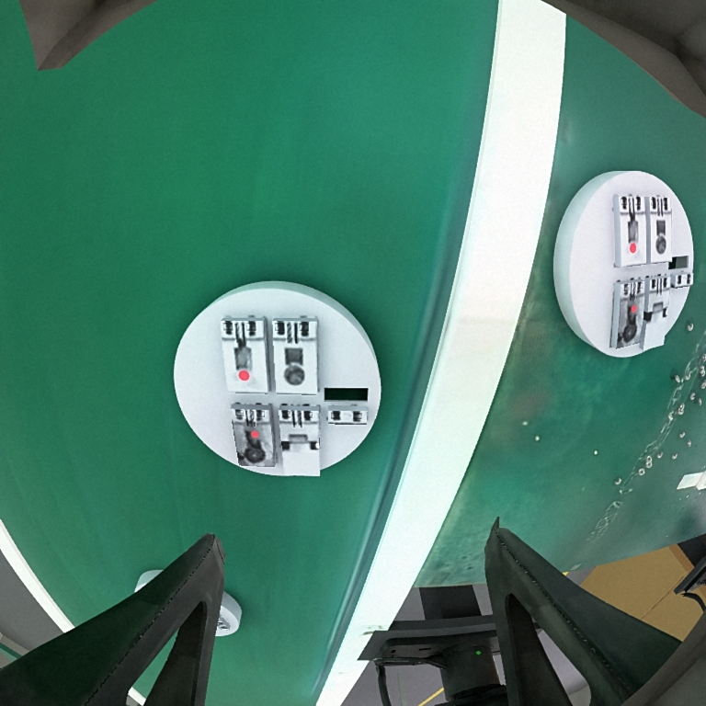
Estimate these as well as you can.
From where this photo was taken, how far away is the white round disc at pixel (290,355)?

Approximately 6.4 in.

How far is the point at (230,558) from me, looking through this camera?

Approximately 9.8 in.

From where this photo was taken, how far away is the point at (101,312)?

Approximately 6.8 in.

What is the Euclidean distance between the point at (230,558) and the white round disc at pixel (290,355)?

Approximately 7.7 in.

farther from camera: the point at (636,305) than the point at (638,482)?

Nope.

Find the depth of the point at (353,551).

Approximately 9.7 in.

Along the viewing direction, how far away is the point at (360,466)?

Approximately 8.5 in.

